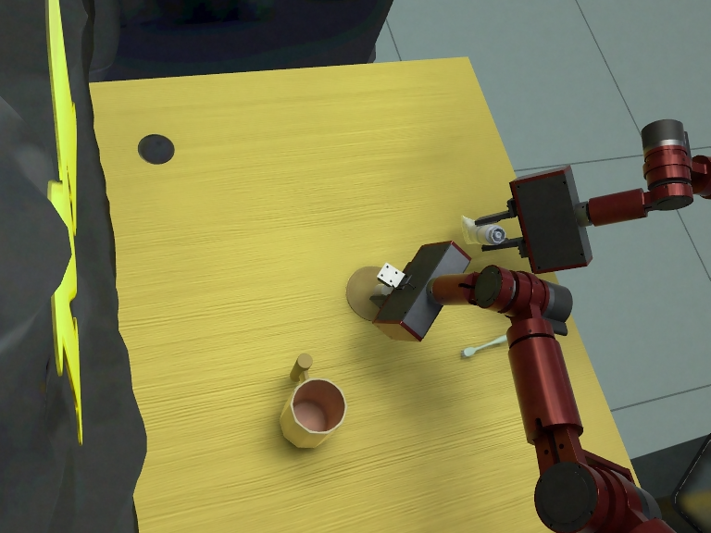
Q1. Is the camera more than 60 cm away from the white toothpaste tube at column 480, row 231? (yes/no)
A1. yes

Q2. For this image, determine the depth of the point at column 246, row 514. No need to be exact.
A2. approx. 101 cm

Q3. Okay, the point at column 549, row 334 versus the beige cup at column 319, row 412: which one's closer to the camera?
A3. the point at column 549, row 334

Q4. The beige cup at column 319, row 412 and the white toothpaste tube at column 480, row 231: distance? No need to be exact.
A4. approx. 37 cm

